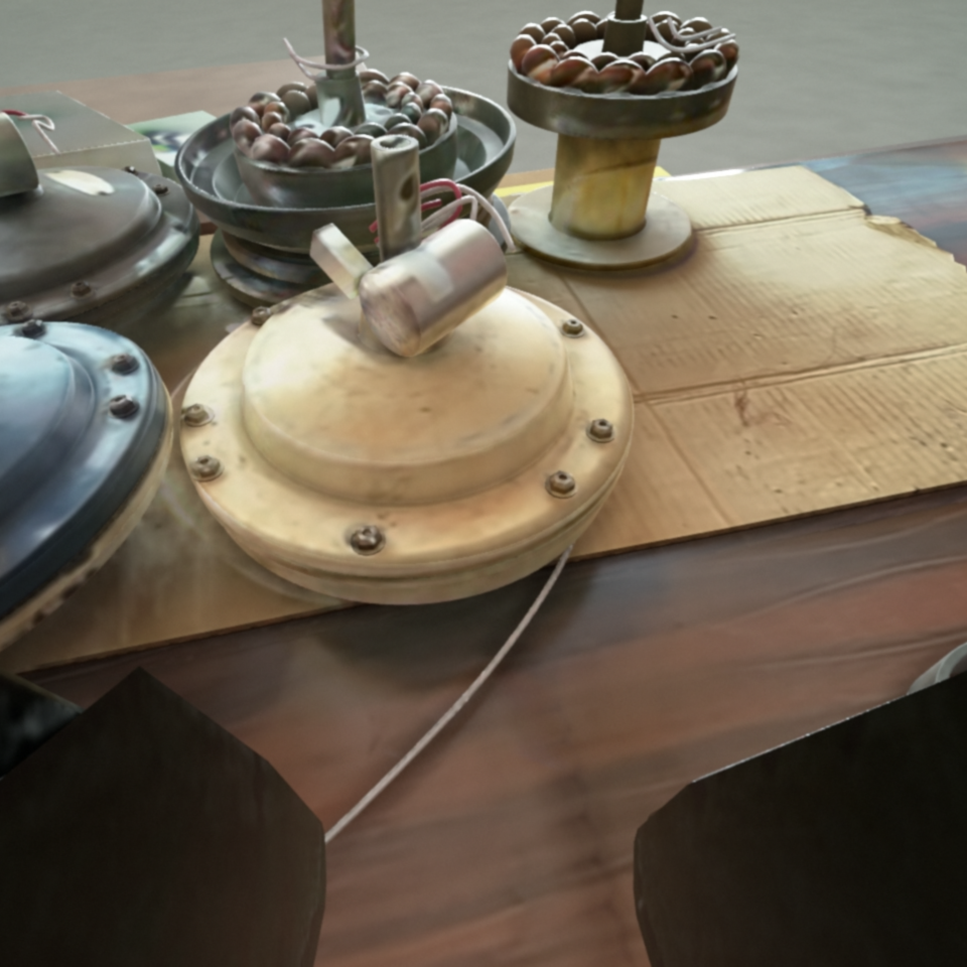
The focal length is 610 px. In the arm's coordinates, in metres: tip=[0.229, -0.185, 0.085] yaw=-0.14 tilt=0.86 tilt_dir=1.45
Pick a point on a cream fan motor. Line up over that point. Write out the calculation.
Cream fan motor: pixel (422, 401)
Spot straight below the gripper: (471, 935)
Offset right in the image ≈ -0.014 m
Offset up in the image ≈ 0.141 m
Image right, in the arm's axes = (cos(yaw), sin(yaw)) = (cos(-0.14), sin(-0.14)) = (0.990, -0.140)
Image up, in the arm's axes = (-sin(yaw), cos(yaw)) = (0.140, 0.990)
Move = offset right · image right + offset up · image up = -0.014 · (0.990, -0.140) + 0.141 · (0.140, 0.990) = (0.006, 0.142) m
New position = tip + move = (0.229, -0.185) + (0.006, 0.142) = (0.235, -0.043) m
Length of the move = √(0.006² + 0.142²) = 0.142 m
Already lined up (within 0.02 m)? 0.142 ≥ 0.02, so no
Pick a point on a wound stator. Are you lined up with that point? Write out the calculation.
Wound stator: pixel (596, 66)
Spot straight below the gripper: (471, 935)
Offset right in the image ≈ 0.076 m
Offset up in the image ≈ 0.367 m
Image right, in the arm's axes = (cos(yaw), sin(yaw)) = (cos(-0.14), sin(-0.14)) = (0.990, -0.140)
Image up, in the arm's axes = (-sin(yaw), cos(yaw)) = (0.140, 0.990)
Move = offset right · image right + offset up · image up = 0.076 · (0.990, -0.140) + 0.367 · (0.140, 0.990) = (0.127, 0.353) m
New position = tip + move = (0.229, -0.185) + (0.127, 0.353) = (0.356, 0.168) m
Length of the move = √(0.127² + 0.353²) = 0.375 m
Lined up (within 0.02 m)? 0.375 ≥ 0.02, so no
